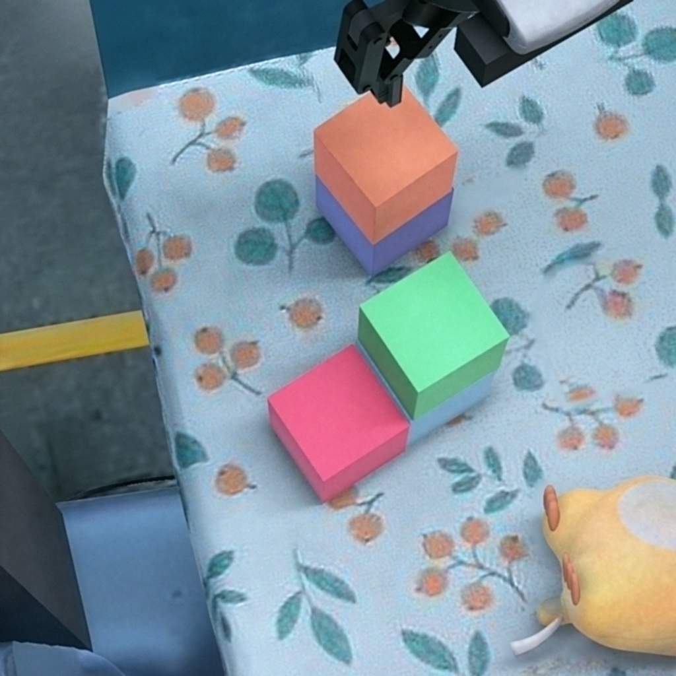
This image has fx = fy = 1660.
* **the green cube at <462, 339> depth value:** 107 centimetres
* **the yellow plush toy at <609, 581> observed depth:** 105 centimetres
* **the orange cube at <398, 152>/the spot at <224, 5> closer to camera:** The orange cube at <398, 152>
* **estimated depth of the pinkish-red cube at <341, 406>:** 112 centimetres
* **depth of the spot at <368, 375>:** 113 centimetres
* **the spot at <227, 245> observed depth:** 124 centimetres
